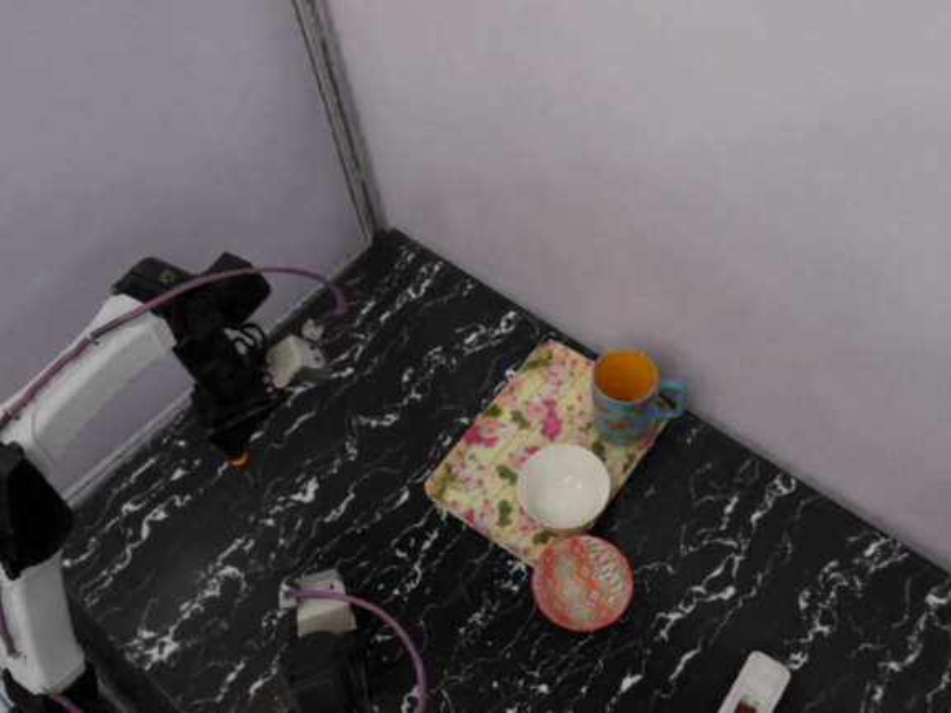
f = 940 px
The breadth of the bowl at pixel [567, 502] is about 11.9 cm.
The red patterned bowl at pixel [572, 585] lies at roughly 114.9 cm from the camera.
The camera is separated from the bowl at pixel [567, 502] by 120.9 cm.
The distance separating the white remote control at pixel [766, 687] and the bowl at pixel [567, 502] is roughly 32.1 cm.
Edge to edge, the red patterned bowl at pixel [572, 585] spans 11.8 cm.
The image puts the blue mug at a depth of 125.0 cm.
Taking depth into account, the blue mug at pixel [621, 373] and the red patterned bowl at pixel [572, 585] are 28.5 cm apart.
The depth of the white remote control is 105.2 cm.
